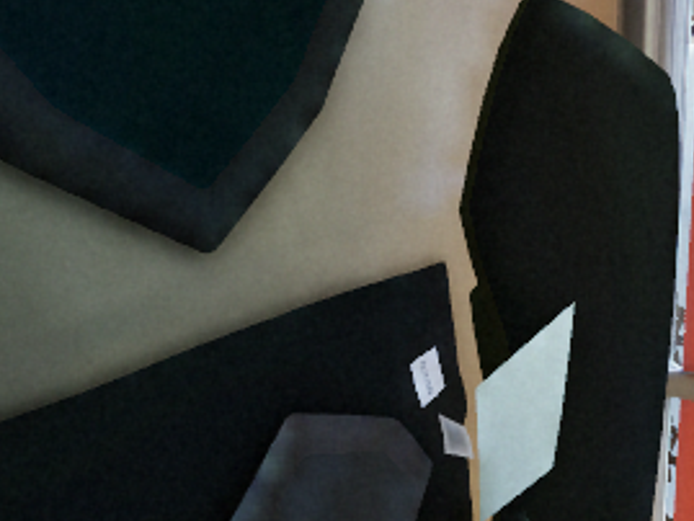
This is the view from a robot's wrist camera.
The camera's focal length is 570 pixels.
Which is further off, the surface at [197, 16] or the surface at [24, 101]? Use a full sentence. Comparing the surface at [197, 16] with the surface at [24, 101], the object at greater depth is the surface at [197, 16].
What is the depth value of the surface at [176, 150]? A rough figure will do. Use a full sentence. The distance from the camera to the surface at [176, 150] is 0.28 meters.
I'm checking: the surface at [568, 519] further than 0.28 meters from the camera? (yes/no) No.
